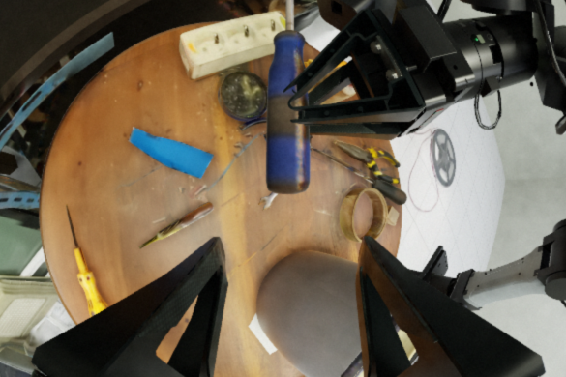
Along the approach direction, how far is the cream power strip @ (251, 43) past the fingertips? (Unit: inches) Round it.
10 in
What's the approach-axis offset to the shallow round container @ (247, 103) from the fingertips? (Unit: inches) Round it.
9 in
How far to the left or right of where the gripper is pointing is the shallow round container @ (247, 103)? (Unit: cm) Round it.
6 cm left
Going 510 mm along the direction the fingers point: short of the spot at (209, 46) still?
no
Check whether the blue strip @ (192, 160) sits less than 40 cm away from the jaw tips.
yes
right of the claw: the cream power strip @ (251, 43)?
no
